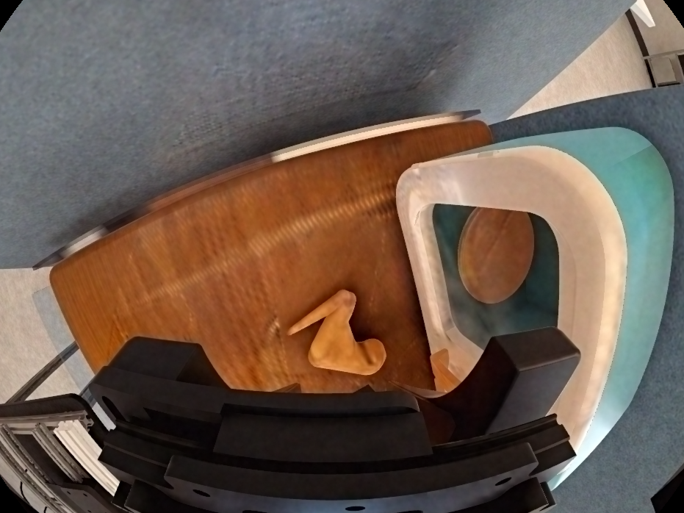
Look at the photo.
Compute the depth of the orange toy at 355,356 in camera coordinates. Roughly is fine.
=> 18 centimetres
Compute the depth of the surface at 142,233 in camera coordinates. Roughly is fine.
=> 16 centimetres
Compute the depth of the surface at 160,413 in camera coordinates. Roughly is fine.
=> 4 centimetres
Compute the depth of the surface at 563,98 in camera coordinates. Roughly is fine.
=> 100 centimetres
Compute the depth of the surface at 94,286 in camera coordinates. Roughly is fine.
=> 15 centimetres
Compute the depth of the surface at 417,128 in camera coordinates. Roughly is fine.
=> 19 centimetres
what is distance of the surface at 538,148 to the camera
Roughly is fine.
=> 7 centimetres
